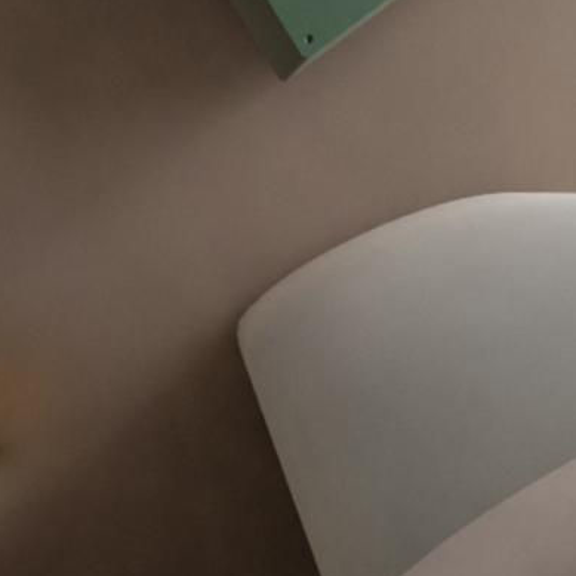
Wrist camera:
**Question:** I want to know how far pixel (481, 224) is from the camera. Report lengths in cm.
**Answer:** The camera is 88.0 centimetres from pixel (481, 224).

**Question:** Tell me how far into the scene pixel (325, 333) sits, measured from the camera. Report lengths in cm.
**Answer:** 74.5 centimetres or so.

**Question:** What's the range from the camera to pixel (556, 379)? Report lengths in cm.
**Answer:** That's 43.3 centimetres.

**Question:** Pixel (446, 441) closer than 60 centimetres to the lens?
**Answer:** yes

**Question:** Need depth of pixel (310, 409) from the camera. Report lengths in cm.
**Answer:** Somewhere near 60.3 centimetres.

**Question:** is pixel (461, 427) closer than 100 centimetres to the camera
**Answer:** yes

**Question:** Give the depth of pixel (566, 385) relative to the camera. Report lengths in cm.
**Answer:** Close to 42.2 centimetres.

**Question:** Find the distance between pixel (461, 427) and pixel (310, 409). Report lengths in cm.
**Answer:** About 20.0 centimetres apart.

